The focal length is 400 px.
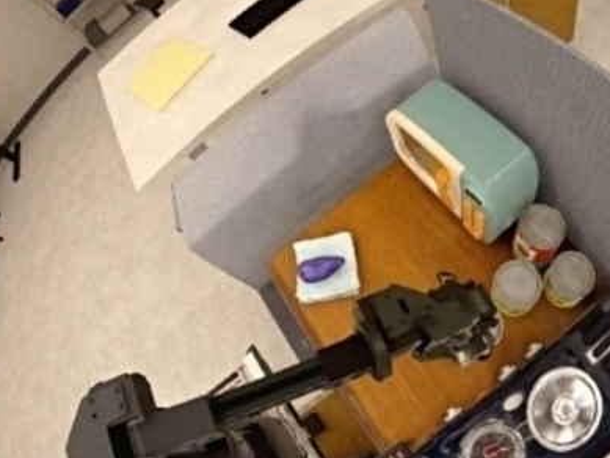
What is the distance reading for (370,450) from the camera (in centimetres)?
93.7

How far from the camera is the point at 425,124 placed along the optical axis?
50.9 centimetres

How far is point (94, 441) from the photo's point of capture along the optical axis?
22.0 centimetres

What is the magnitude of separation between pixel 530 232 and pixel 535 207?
0.124ft

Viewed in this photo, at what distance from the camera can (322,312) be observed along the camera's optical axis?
0.623 meters

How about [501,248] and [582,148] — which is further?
[501,248]

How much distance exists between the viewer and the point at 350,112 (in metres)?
0.687

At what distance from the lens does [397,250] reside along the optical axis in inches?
24.27

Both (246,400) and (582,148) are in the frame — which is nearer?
(246,400)

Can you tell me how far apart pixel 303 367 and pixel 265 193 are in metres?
0.488

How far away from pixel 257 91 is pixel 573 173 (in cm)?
67.6

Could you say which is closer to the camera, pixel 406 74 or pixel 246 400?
pixel 246 400

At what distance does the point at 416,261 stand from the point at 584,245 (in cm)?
26.9

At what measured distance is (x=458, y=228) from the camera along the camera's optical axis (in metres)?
0.591

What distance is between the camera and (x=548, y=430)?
14.29 inches

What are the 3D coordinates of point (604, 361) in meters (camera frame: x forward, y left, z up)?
(0.395, -0.395, -0.158)

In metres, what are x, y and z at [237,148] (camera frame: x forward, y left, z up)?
(0.696, 0.119, 0.146)
